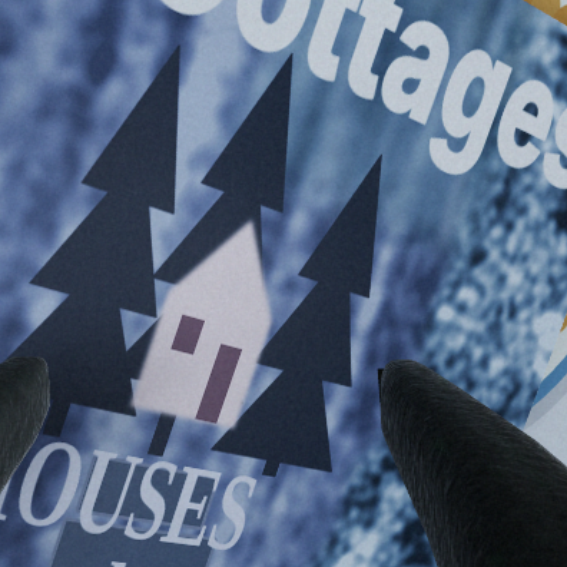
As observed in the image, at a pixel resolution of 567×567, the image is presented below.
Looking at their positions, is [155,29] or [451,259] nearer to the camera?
[155,29]

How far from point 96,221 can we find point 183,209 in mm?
20

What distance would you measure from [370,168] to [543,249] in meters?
0.064

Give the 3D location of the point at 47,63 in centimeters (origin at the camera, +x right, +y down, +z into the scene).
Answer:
(-4.5, -4.2, 19.6)

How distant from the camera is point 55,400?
0.215 metres

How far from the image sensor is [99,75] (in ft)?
0.662

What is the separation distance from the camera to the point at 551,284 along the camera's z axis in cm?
28.4

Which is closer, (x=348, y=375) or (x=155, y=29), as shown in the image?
(x=155, y=29)

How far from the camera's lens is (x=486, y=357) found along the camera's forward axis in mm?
278

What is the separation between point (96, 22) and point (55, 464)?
0.092 m

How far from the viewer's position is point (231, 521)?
0.812 feet

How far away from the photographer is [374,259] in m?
0.250

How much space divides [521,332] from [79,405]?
0.126m

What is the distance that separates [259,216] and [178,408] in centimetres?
4.7

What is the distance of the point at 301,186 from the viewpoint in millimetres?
234

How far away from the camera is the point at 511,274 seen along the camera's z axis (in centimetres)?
27.5

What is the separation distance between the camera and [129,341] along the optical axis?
220mm

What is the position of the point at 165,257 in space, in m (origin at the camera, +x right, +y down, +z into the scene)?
(-0.025, -0.006, 0.220)

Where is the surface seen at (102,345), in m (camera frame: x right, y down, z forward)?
(-0.038, 0.013, 0.217)

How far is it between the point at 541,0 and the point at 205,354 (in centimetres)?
12.2
